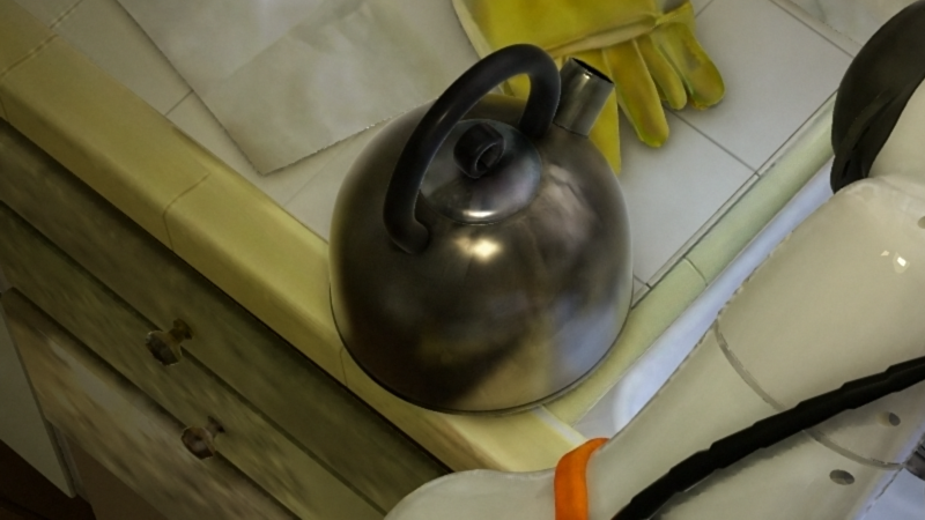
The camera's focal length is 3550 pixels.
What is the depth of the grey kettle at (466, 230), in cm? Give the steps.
True size ≈ 18.6 cm
Edge pixels: (329, 235), (631, 225)
Size in the image = √((631 - 329)² + (235 - 225)²) = 302 px
Distance from the camera = focal length × true size / size in the image = 3550 × 18.6 / 302 = 218.6 cm
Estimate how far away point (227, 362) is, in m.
2.428
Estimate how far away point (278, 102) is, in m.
2.341
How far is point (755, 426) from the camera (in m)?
1.569
